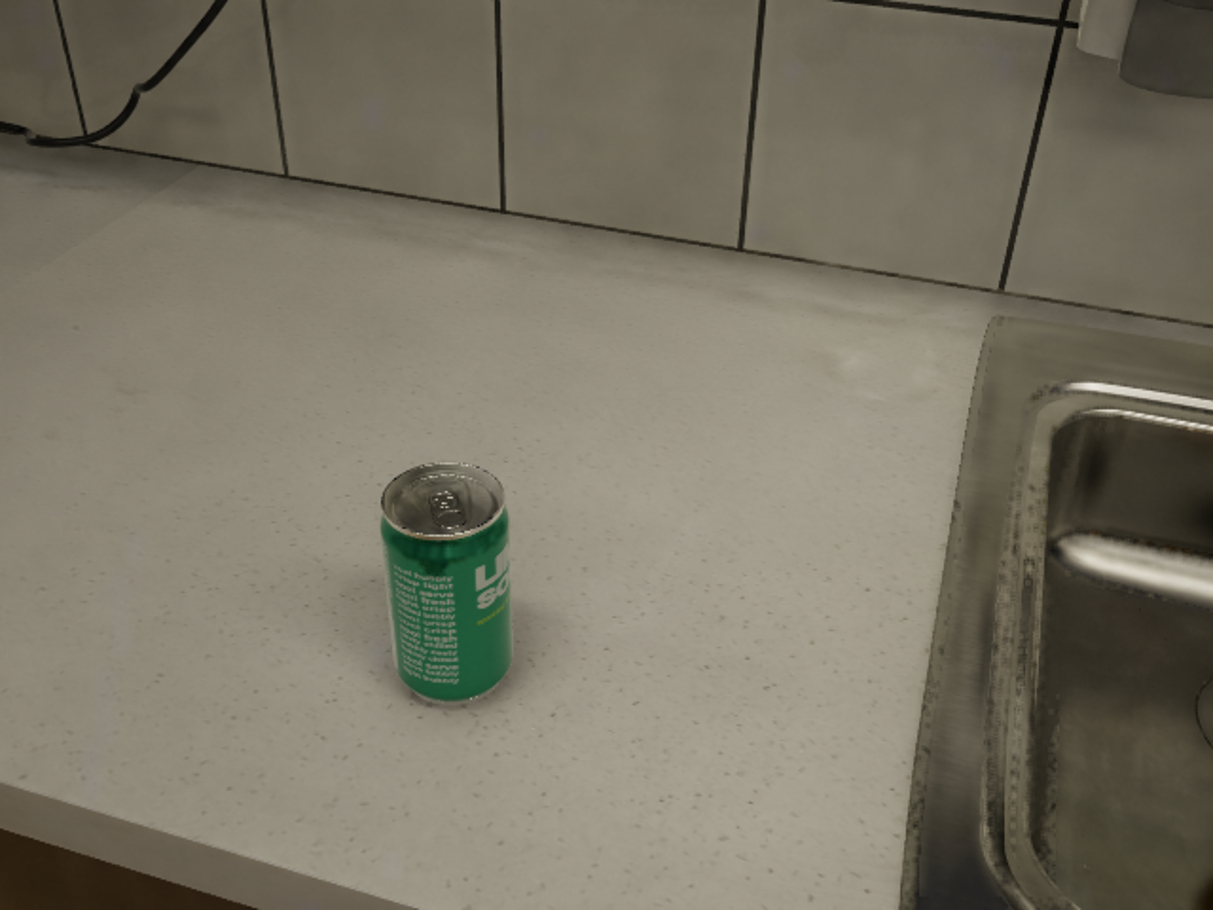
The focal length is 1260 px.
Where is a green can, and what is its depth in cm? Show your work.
Pixel: (442, 533)
Opposite edges: (442, 462), (451, 705)
Size in pixels = √((451 − 442)² + (705 − 462)²) = 243 px
Real size ≈ 11.3 cm
Depth = focal length × real size ÷ size in pixels = 1260 × 11.3 ÷ 243 = 58.6 cm
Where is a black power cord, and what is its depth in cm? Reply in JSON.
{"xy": [198, 31], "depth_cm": 94.0}
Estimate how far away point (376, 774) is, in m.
0.561
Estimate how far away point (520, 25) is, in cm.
95.4
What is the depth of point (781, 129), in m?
0.937
